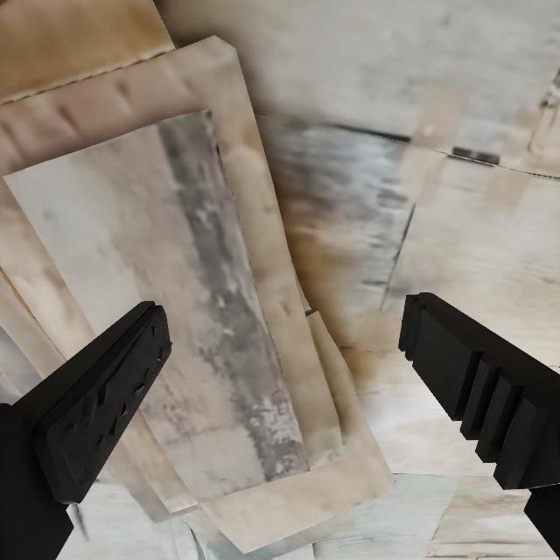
For alignment with the loose wooden tile @ <51, 123>, how much vertical motion in the tool frame does the gripper need?
Answer: up by 5.2 cm
How far must the end effector move forward until its tips are level with the spot at <29, 72>?
Answer: 3.5 cm
For the gripper to line up with the spot at <181, 143>, what vertical move in the gripper's own frame is needed?
Answer: up by 4.7 cm
